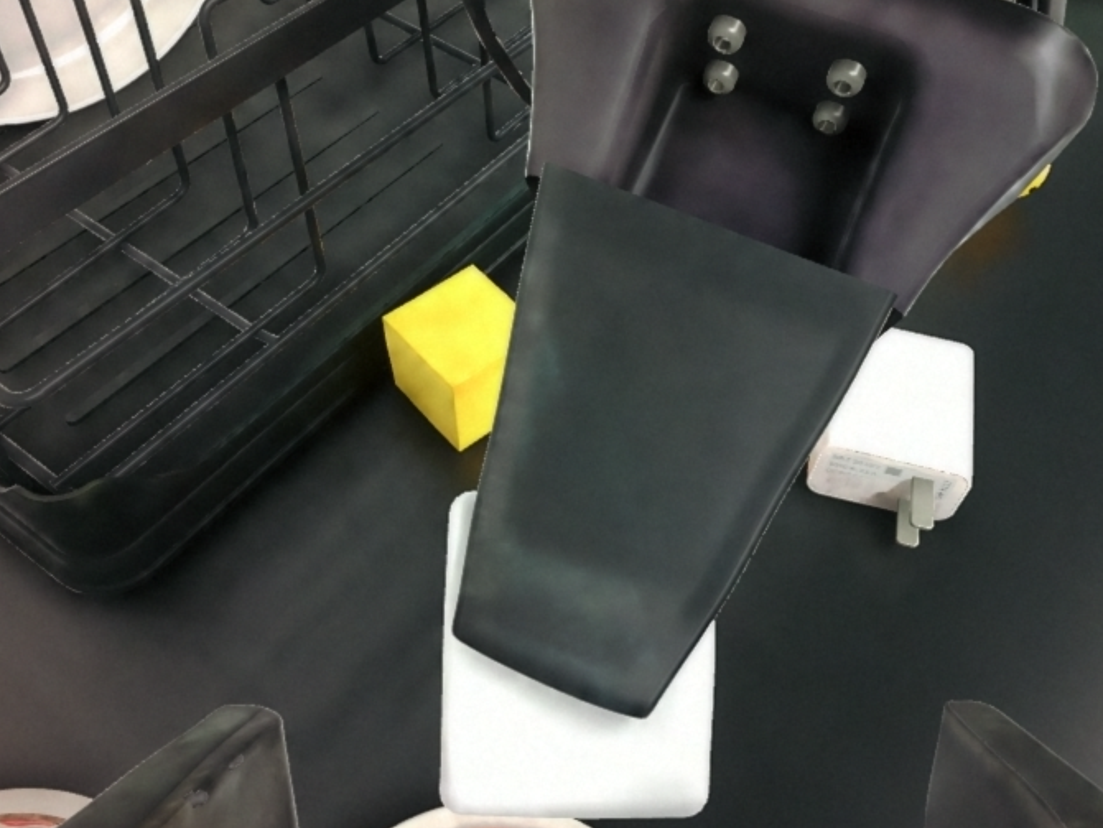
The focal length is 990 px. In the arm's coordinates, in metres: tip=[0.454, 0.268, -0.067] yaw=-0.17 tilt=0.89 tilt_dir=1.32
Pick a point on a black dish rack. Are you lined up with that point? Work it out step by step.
Black dish rack: at (336, 10)
Spot straight below the gripper: (594, 805)
Error right in the picture ≈ -0.061 m
Error up in the picture ≈ 0.183 m
Picture right, in the arm's axes = (cos(yaw), sin(yaw)) = (cos(-0.17), sin(-0.17)) = (0.986, -0.169)
Picture up, in the arm's axes = (-sin(yaw), cos(yaw)) = (0.169, 0.986)
Move = error right × picture right + error up × picture up = -0.061 × (0.986, -0.169) + 0.183 × (0.169, 0.986) = (-0.029, 0.191) m
Goal = tip + move = (0.454, 0.268) + (-0.029, 0.191) = (0.425, 0.459) m
Length of the move = √((-0.029)² + 0.191²) = 0.193 m
Lined up (within 0.02 m)? 0.193 ≥ 0.02, so no
